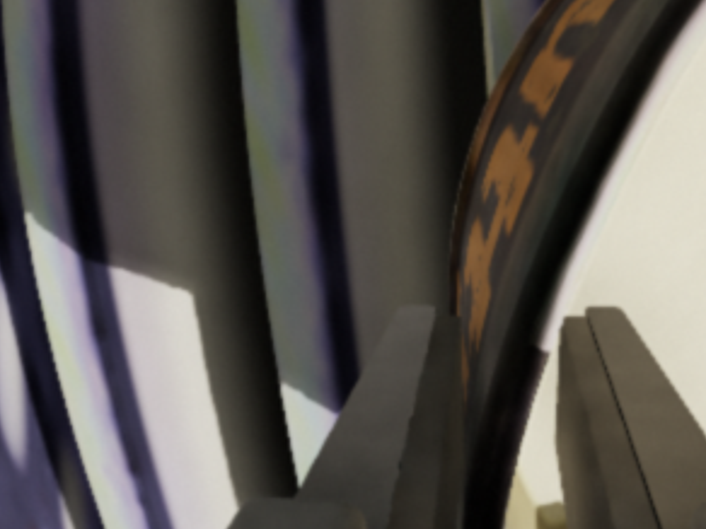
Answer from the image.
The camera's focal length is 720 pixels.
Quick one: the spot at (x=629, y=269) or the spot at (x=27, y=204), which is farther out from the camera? spot at (x=27, y=204)
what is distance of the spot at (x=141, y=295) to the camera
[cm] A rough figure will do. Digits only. 13
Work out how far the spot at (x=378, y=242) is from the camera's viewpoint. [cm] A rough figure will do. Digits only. 13
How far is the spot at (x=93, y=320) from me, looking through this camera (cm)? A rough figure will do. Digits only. 13
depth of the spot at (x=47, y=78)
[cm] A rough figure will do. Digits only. 12
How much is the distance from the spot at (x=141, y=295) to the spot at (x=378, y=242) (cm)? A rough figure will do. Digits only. 5
